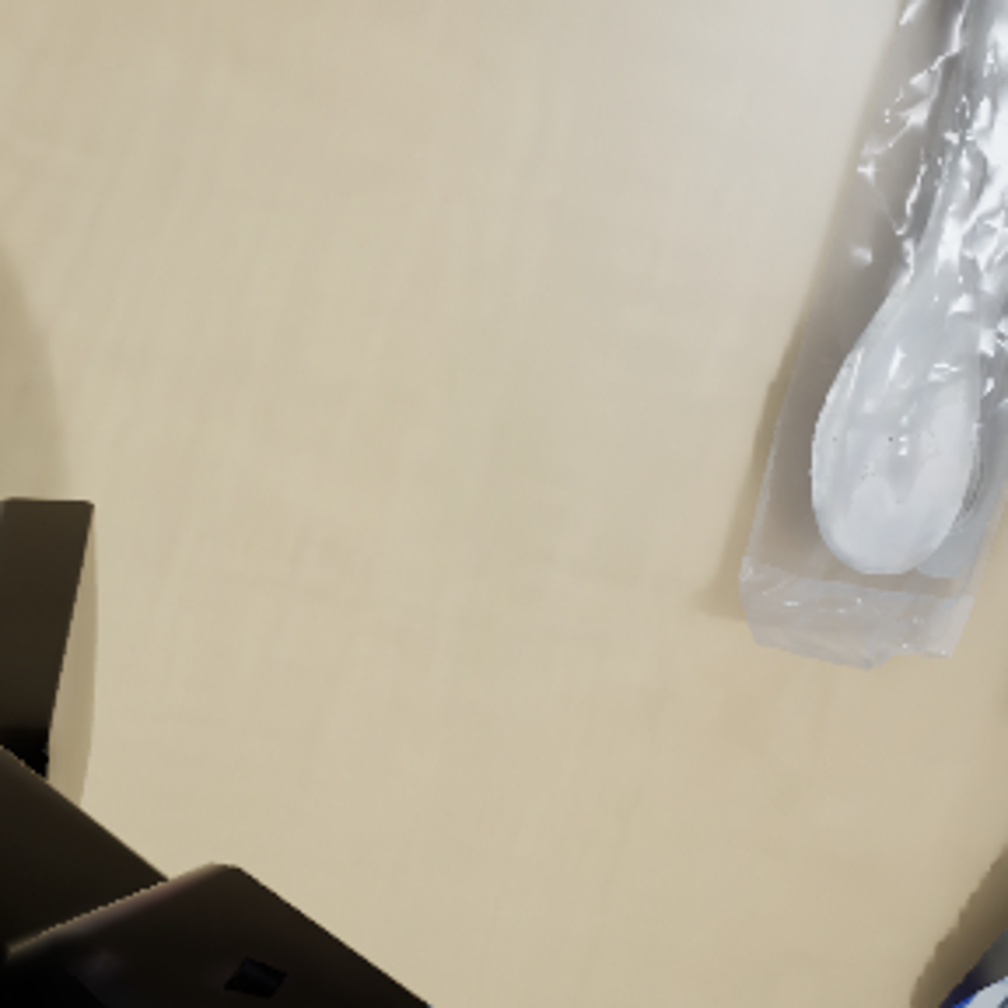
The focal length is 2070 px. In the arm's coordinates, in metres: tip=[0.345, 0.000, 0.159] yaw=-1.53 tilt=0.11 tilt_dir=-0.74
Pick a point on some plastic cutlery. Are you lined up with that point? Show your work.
Plastic cutlery: at (946, 411)
Where the gripper would land: (339, 127)
Offset right in the picture: about 0.117 m
Offset up in the picture: about -0.046 m
Picture right, in the arm's axes = (cos(yaw), sin(yaw)) = (cos(-1.53), sin(-1.53)) = (0.041, -0.999)
Picture up, in the arm's axes = (-sin(yaw), cos(yaw)) = (0.999, 0.041)
Move = offset right * picture right + offset up * picture up = 0.117 * (0.041, -0.999) + (-0.046) * (0.999, 0.041) = (-0.041, -0.119) m
Target = tip + move = (0.345, 0.000) + (-0.041, -0.119) = (0.304, -0.119) m
Length of the move = sqrt((-0.041)^2 + (-0.119)^2) = 0.126 m
Lined up (within 0.02 m)? 0.126 >= 0.02, so no
